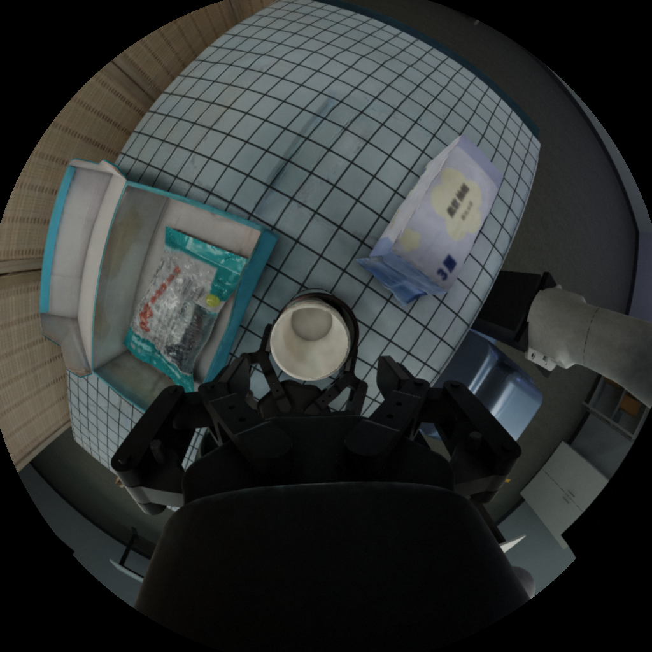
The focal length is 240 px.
does the camera sit more than 40 cm from the point at [287, 174] No.
does the camera sit more than 50 cm from the point at [427, 205] No.
does the camera sit more than 40 cm from the point at [228, 216] No.
does the camera sit more than 40 cm from the point at [490, 176] No.
does the camera sit more than 10 cm from the point at [474, 141] Yes.
does the camera sit more than 50 cm from the point at [286, 396] No.
